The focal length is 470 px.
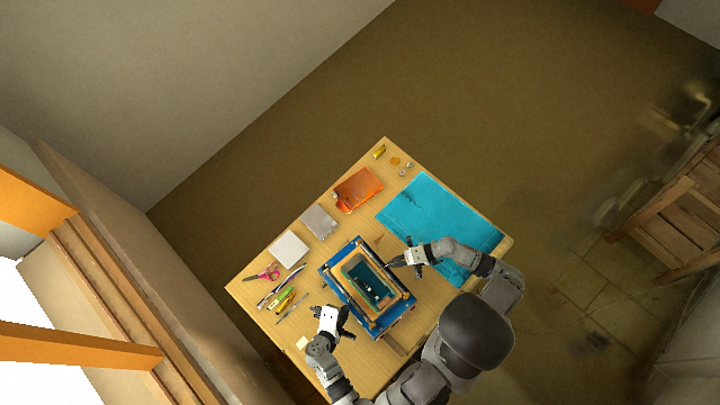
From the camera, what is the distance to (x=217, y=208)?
7.820 ft

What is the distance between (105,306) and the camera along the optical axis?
1.353 metres

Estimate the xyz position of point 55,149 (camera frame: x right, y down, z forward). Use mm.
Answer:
(-1147, -201, 1758)

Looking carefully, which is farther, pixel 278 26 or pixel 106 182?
pixel 278 26

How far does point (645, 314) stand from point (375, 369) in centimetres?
140.8

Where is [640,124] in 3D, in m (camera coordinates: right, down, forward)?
(1.450, -0.404, 2.411)

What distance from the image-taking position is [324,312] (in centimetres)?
119.4

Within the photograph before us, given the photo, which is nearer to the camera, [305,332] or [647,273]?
[305,332]

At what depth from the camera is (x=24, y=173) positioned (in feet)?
4.460

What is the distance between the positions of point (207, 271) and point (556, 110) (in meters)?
1.971

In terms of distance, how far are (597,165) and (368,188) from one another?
1.424 m

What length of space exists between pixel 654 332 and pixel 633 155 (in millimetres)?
868

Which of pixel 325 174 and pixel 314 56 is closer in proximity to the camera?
pixel 325 174

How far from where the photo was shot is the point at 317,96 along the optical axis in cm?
261.3

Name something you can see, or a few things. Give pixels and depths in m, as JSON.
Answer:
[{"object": "orange flat package", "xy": [362, 191], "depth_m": 1.524}, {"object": "phone screen", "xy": [376, 295], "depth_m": 1.289}, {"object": "white square box", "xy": [296, 251], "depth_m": 1.456}]

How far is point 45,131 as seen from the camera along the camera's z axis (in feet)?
5.507

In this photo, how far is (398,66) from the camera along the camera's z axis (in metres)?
2.654

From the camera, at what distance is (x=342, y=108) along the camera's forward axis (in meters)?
2.570
